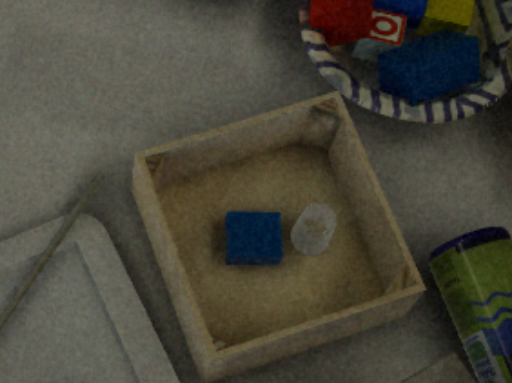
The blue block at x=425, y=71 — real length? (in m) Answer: approx. 0.067 m
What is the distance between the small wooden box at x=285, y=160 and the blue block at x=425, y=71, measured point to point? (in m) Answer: approx. 0.103 m
